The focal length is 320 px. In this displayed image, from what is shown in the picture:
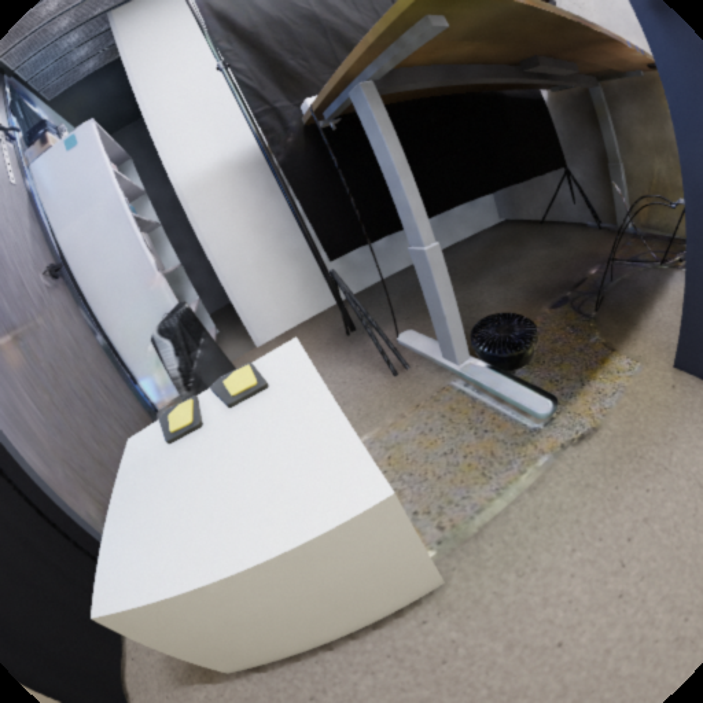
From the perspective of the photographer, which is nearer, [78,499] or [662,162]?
[78,499]

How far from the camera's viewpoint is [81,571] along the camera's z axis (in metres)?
0.48

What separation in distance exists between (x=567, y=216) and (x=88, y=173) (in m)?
2.74

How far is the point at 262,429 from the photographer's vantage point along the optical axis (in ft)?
1.61

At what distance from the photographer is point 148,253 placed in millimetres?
1374

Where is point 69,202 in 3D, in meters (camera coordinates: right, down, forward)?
(-1.459, -0.770, 1.092)

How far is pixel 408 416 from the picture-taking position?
33.71 inches

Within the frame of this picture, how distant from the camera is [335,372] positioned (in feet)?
3.97

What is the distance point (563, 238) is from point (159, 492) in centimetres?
202.3

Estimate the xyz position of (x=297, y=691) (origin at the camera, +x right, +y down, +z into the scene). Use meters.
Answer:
(-0.093, 0.582, 0.327)

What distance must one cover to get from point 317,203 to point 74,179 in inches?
54.76

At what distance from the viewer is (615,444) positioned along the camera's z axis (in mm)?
497

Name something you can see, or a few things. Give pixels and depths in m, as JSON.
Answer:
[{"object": "black disc", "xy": [518, 346], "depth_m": 0.820}]

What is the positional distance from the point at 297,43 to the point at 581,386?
53.51 inches

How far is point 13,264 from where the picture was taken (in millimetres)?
728

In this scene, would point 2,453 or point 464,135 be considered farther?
point 464,135

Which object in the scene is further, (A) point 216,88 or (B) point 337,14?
(A) point 216,88

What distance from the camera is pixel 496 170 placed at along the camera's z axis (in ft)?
3.85
